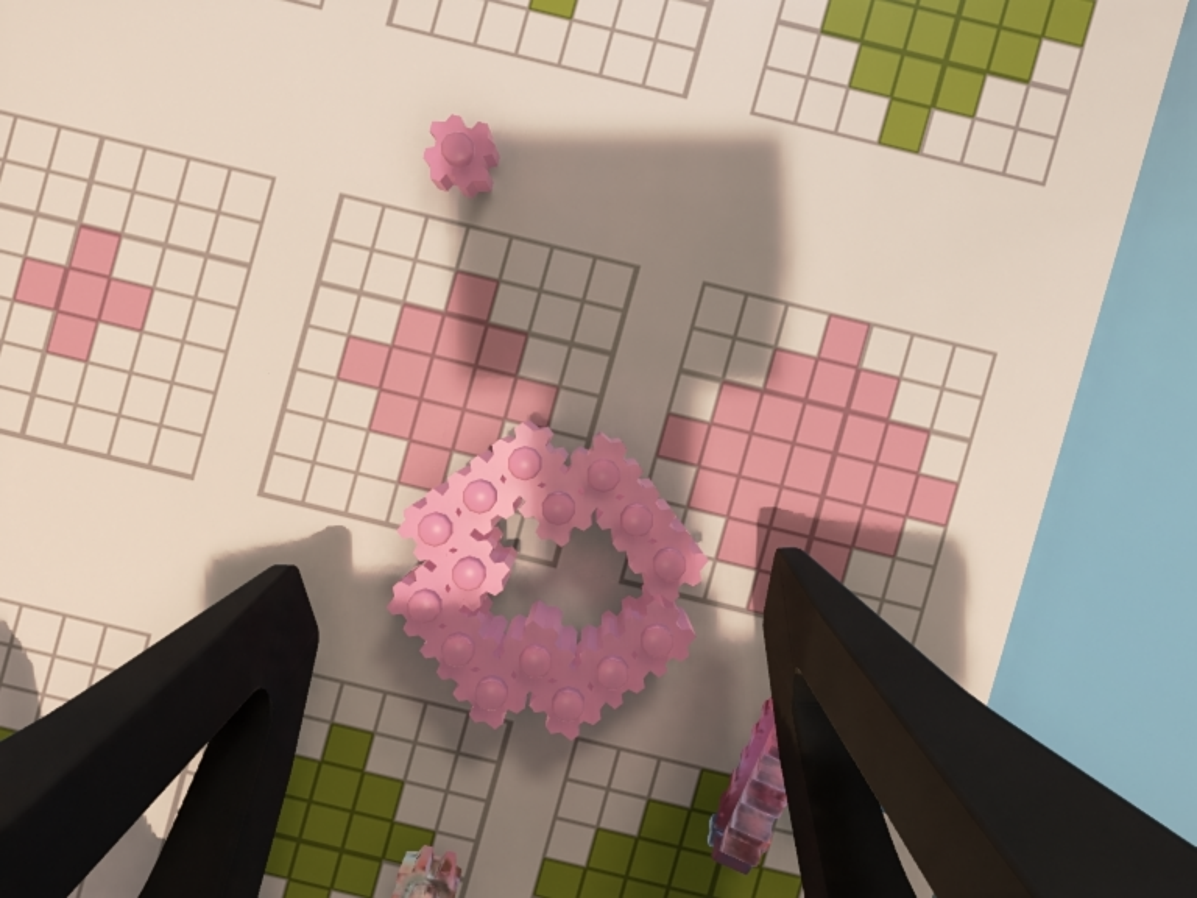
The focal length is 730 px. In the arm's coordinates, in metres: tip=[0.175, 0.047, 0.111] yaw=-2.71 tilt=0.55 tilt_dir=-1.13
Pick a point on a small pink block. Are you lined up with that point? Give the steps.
Small pink block: pixel (455, 159)
Spot straight below the gripper: (544, 568)
Error right in the picture ≈ -0.011 m
Error up in the picture ≈ 0.057 m
Picture right, in the arm's axes = (cos(yaw), sin(yaw)) = (cos(-2.71), sin(-2.71)) = (-0.908, -0.418)
Picture up, in the arm's axes = (-sin(yaw), cos(yaw)) = (0.418, -0.908)
Move = error right × picture right + error up × picture up = -0.011 × (-0.908, -0.418) + 0.057 × (0.418, -0.908) = (0.034, -0.047) m
Target = tip + move = (0.175, 0.047) + (0.034, -0.047) = (0.209, 0.000) m
Distance to move = √(0.034² + (-0.047)²) = 0.058 m
Lined up (within 0.02 m)? 0.058 ≥ 0.02, so no
